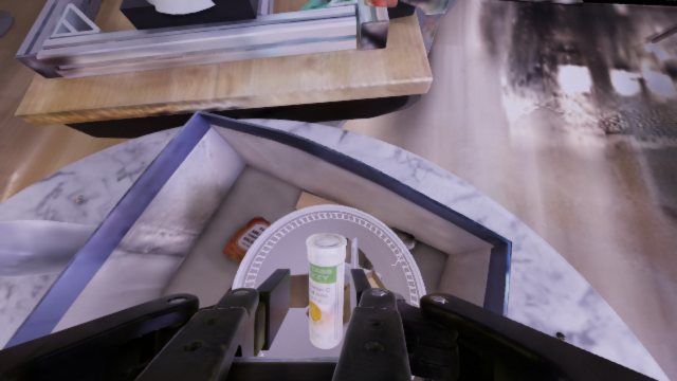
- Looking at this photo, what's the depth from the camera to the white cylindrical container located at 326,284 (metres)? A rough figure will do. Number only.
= 0.17
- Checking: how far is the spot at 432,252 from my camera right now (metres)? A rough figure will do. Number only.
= 0.28
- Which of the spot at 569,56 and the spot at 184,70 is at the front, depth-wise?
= spot at 184,70
